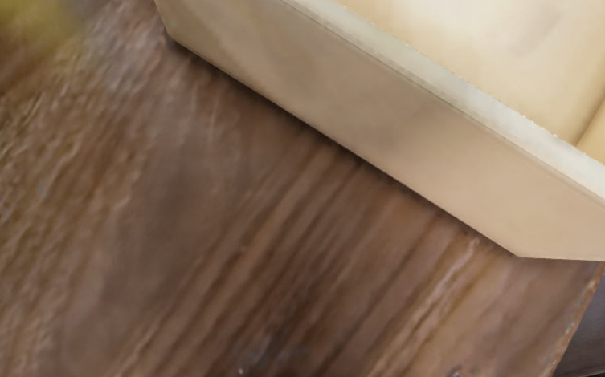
Query: Camera distance of the surface at x=427, y=298? Reply in plain English.
Result: The camera is separated from the surface at x=427, y=298 by 144mm.
Query: Tell me the distance from the camera to the surface at x=417, y=76. Reply in plain English.
Result: In camera coordinates, the surface at x=417, y=76 has a depth of 86mm.
Query: i need the depth for the surface at x=259, y=139
Reply in plain English.
Result: The distance from the camera to the surface at x=259, y=139 is 146mm.
Query: How far does the surface at x=259, y=139 sit from the surface at x=406, y=305? Reply in plain English.
Result: distance from the surface at x=406, y=305 to the surface at x=259, y=139 is roughly 70mm
Query: How far from the camera would you say the surface at x=294, y=216 is? Reply in plain English.
Result: Along the camera's viewing axis, the surface at x=294, y=216 is 144mm out.
Query: how far away is the surface at x=406, y=305 from the camera in this shot
Reply in plain English.
Result: The depth of the surface at x=406, y=305 is 144mm.
Query: For the log: distance between the surface at x=175, y=219 and the surface at x=427, y=298? Reply in plain English.
Result: The segment joining the surface at x=175, y=219 and the surface at x=427, y=298 has a length of 83mm.
